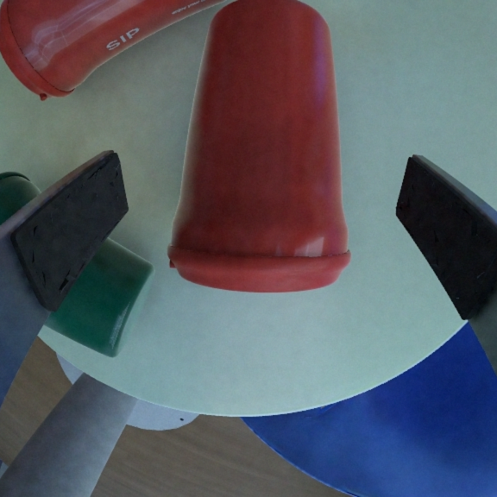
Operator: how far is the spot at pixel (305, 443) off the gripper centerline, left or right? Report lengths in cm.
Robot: Just about 4.5 centimeters right.
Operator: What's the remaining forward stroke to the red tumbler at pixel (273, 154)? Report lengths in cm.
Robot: The red tumbler at pixel (273, 154) is 1.5 centimeters ahead.
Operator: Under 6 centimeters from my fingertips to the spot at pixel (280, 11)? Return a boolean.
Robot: false
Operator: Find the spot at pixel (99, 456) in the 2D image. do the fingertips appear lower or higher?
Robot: The fingertips are higher in the 2D image.
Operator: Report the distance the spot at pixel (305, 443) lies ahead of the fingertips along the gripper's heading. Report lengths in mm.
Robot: Close to 21 millimeters.
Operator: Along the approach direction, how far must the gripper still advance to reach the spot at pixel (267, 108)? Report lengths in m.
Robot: 0.025 meters from the fingertips.
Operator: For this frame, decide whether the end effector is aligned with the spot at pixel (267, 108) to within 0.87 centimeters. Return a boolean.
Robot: false
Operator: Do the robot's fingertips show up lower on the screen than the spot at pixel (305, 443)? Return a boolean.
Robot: False.
